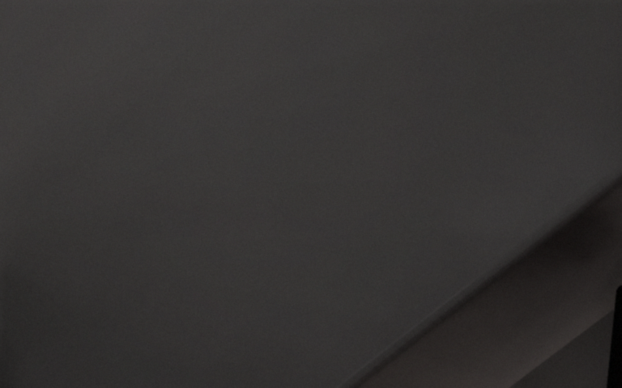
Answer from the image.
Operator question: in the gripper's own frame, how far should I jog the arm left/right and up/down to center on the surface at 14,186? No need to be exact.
0.03 metres to the left; 0.02 metres up
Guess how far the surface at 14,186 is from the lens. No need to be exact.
0.09 metres
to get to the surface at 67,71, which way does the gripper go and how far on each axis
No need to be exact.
0.03 metres to the left; 0.04 metres up; 0.01 metres forward
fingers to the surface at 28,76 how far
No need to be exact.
0.05 metres
